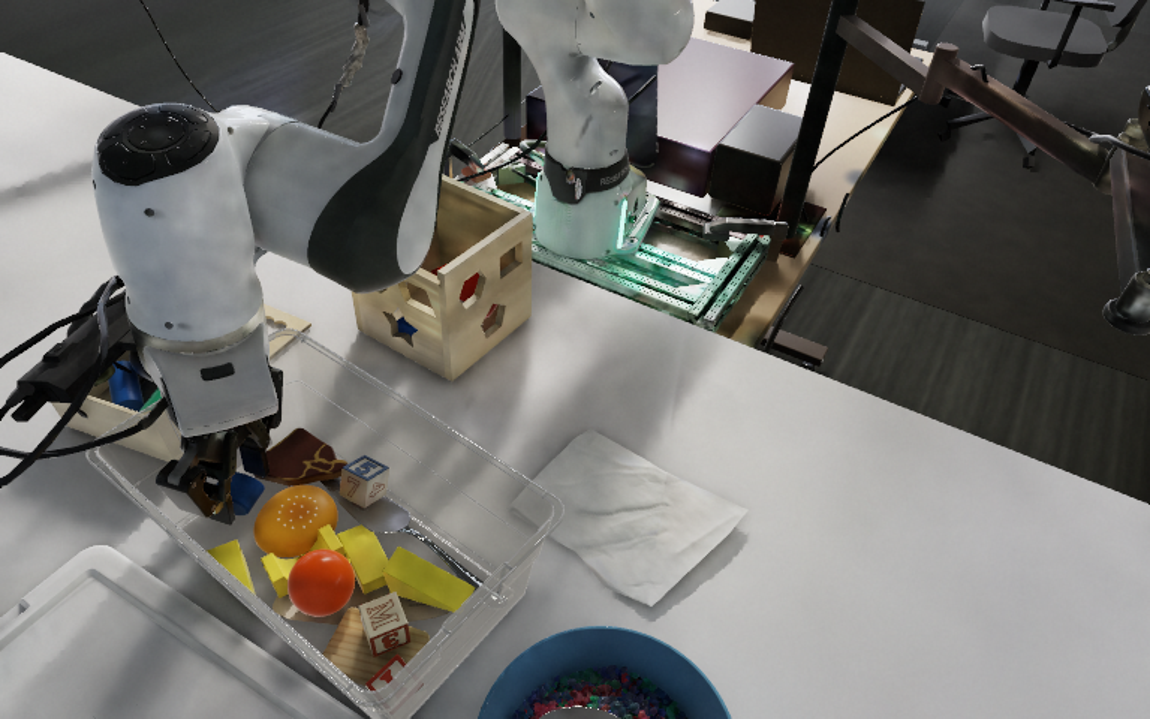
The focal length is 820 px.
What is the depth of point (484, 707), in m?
0.546
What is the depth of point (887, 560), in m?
0.726
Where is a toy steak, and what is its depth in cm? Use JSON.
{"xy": [292, 454], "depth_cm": 76.0}
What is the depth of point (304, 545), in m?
0.692
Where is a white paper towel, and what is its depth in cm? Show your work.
Pixel: (664, 535)
Endpoints: (536, 476), (700, 560)
Size in the image = √((700 - 536)² + (560 - 476)²) = 184 px
True size ≈ 16.8 cm
Depth = focal length × true size / size in the image = 820 × 16.8 / 184 = 74.9 cm
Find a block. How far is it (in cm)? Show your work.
Pixel: (378, 617)
Endpoints: (375, 599), (393, 648)
Size in the image = √((393 - 375)² + (648 - 599)²) = 52 px
True size ≈ 4.0 cm
Depth = focal length × true size / size in the image = 820 × 4.0 / 52 = 63.1 cm
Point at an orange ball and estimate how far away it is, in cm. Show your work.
Pixel: (334, 578)
Endpoints: (287, 583), (354, 583)
Size in the image = 354 - 287 = 67 px
True size ≈ 5.0 cm
Depth = focal length × true size / size in the image = 820 × 5.0 / 67 = 61.2 cm
